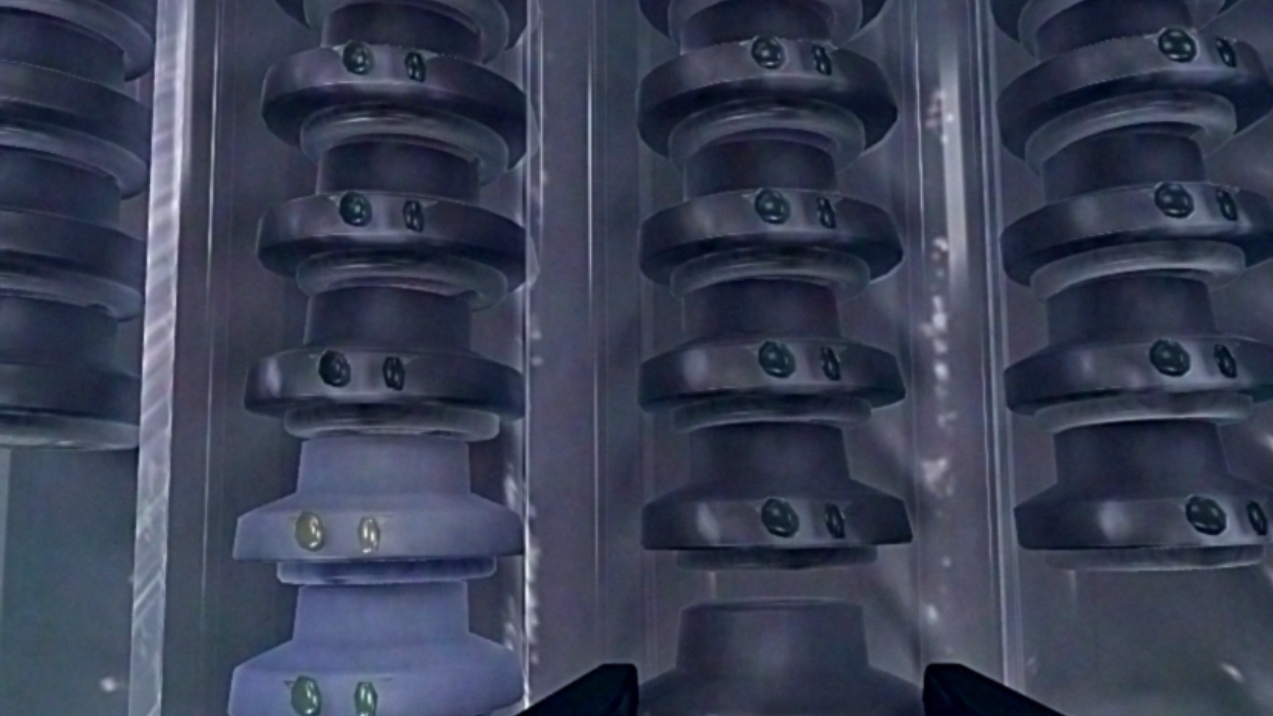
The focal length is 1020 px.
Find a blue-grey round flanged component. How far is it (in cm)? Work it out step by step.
Location: (382, 514)
Edge pixels: (257, 508), (508, 508)
Apparent span = 508 - 257 = 251 px
True span: about 3.3 cm
Distance = focal length * true span / apparent span = 1020 * 3.3 / 251 = 13.4 cm
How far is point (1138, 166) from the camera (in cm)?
14.1
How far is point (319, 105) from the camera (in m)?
0.140
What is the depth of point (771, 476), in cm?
13.7
